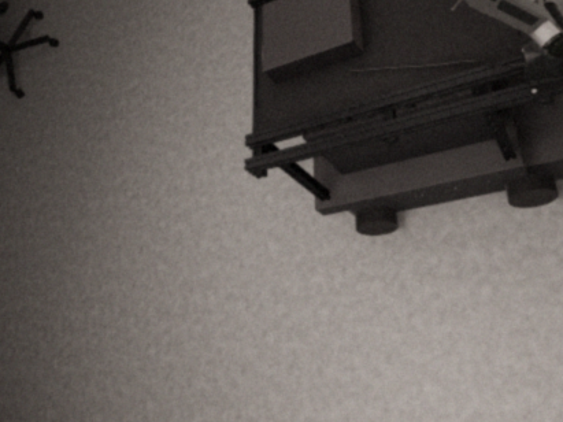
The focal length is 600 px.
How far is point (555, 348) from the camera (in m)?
1.66
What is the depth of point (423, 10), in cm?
149.0
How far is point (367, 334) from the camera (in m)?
1.94
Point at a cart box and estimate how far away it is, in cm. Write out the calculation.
Location: (297, 32)
Edges: (263, 43), (360, 11)
Size in the image = √((360 - 263)² + (43 - 11)²) = 102 px
Physical size ≈ 27.0 cm
Depth = focal length · physical size / size in the image = 600 · 27.0 / 102 = 158.8 cm
